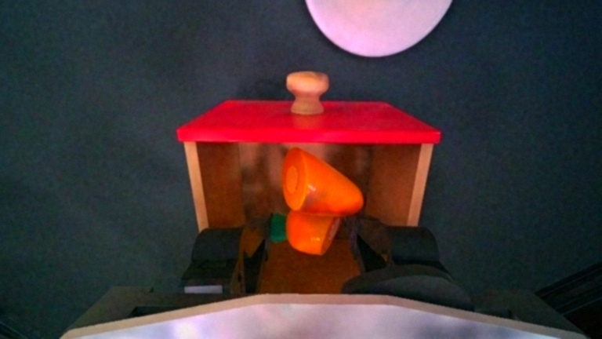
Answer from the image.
In the depth comparison of the spot at (14,222) and the spot at (315,310), the closer one is the spot at (315,310).
From the camera's viewpoint, the farther of the spot at (10,197) and the spot at (497,60) is the spot at (10,197).
The spot at (14,222) and the spot at (190,79) are 0.22 m apart.
